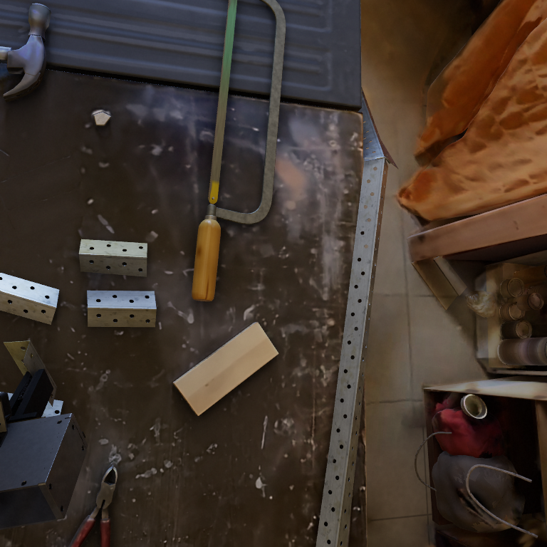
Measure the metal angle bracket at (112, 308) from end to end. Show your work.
Real span: about 8.3 cm
Endpoints: (87, 308), (156, 308)
Span in the image = 156 - 87 = 69 px
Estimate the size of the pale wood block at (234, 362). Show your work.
Real span: about 13.4 cm
Endpoints: (185, 399), (268, 338)
Span in the image = sqrt((268 - 185)^2 + (399 - 338)^2) = 103 px
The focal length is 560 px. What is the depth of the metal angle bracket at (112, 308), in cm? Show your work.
Depth = focal length * real span / span in the image = 560 * 8.3 / 69 = 67.4 cm
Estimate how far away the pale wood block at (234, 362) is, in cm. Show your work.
Depth = focal length * real span / span in the image = 560 * 13.4 / 103 = 72.9 cm
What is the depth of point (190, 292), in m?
0.751
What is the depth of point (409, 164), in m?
1.853
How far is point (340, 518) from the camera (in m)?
0.733
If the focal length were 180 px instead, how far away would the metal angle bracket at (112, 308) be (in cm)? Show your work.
Depth = focal length * real span / span in the image = 180 * 8.3 / 69 = 21.7 cm
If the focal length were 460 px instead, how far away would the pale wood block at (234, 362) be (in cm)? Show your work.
Depth = focal length * real span / span in the image = 460 * 13.4 / 103 = 59.8 cm
